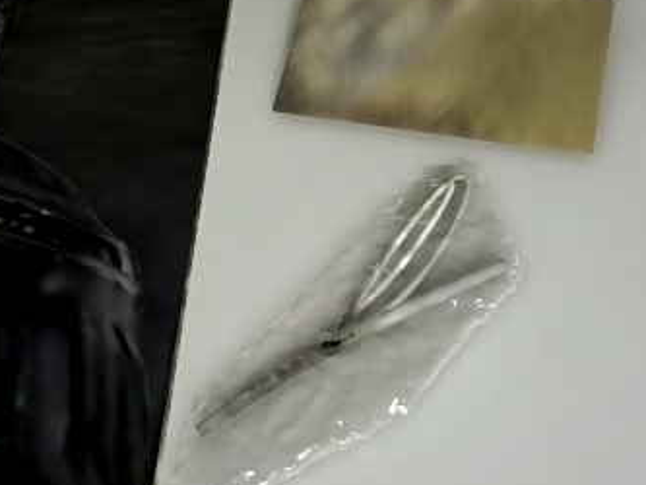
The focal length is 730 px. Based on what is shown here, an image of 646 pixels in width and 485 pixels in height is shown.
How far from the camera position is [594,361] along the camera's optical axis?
0.307 meters

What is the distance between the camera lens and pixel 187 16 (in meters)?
0.716

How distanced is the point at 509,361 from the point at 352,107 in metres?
0.149

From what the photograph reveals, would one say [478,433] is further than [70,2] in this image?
No

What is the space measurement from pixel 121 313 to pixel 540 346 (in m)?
0.252

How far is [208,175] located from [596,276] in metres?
0.192

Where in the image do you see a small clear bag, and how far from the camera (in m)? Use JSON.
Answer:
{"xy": [346, 381], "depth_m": 0.308}

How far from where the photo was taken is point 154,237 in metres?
0.606

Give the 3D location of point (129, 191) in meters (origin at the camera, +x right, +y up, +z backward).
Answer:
(-0.169, 0.045, -0.630)

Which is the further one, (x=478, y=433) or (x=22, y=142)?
(x=22, y=142)

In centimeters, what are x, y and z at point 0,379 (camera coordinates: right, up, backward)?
(-16.2, -6.8, -36.9)

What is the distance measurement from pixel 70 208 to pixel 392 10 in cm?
22.5

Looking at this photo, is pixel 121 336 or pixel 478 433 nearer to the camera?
pixel 478 433

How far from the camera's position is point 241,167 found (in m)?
0.371

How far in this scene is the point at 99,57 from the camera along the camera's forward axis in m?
0.705

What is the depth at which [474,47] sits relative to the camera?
0.373m

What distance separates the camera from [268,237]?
351 millimetres

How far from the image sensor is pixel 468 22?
37.8cm
